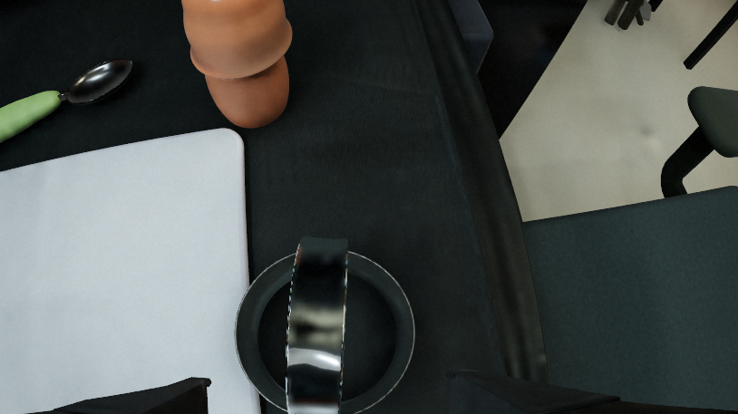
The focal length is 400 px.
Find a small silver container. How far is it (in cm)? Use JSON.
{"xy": [320, 406], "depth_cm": 8.0}
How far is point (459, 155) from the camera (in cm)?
17.5
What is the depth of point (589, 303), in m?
0.308
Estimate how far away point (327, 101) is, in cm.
18.4
